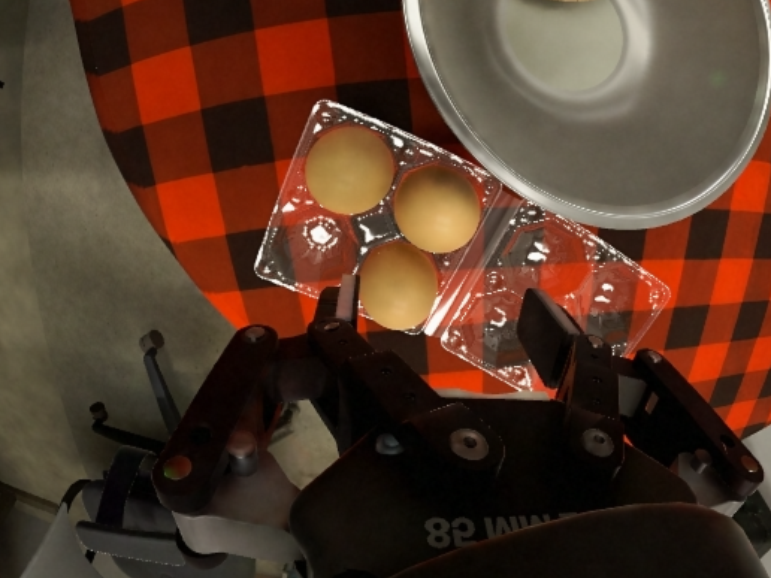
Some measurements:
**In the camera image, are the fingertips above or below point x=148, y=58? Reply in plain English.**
In the camera image, the fingertips are below point x=148, y=58.

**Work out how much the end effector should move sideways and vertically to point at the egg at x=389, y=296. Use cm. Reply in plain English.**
Slide 1.7cm to the left and 1.9cm down.

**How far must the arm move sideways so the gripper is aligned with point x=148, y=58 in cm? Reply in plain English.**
Probably 15.7cm to the left.

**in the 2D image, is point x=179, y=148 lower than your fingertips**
No.

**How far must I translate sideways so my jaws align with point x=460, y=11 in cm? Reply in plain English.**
2.0cm to the right to line up with point x=460, y=11.

